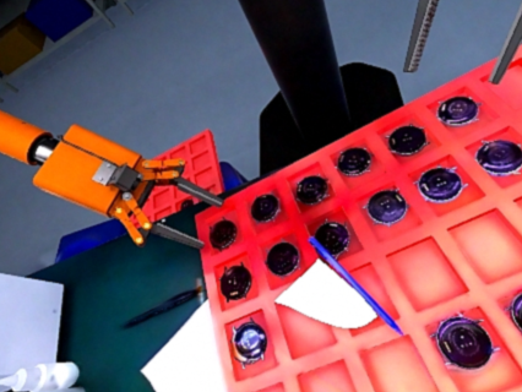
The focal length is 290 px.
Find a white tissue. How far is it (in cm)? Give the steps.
Position in the image: (326, 289)
Edges: (298, 279), (347, 328)
Span in pixels = sqrt((347 - 298)^2 + (328 - 279)^2) = 69 px
Real span: about 7.3 cm
Depth = focal length * real span / span in pixels = 290 * 7.3 / 69 = 30.7 cm
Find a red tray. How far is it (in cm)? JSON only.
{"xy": [514, 237], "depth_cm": 28.7}
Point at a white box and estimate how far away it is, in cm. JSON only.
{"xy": [14, 330], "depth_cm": 40.9}
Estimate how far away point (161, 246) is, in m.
0.470
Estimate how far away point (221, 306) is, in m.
0.359
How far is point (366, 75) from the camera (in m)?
0.945
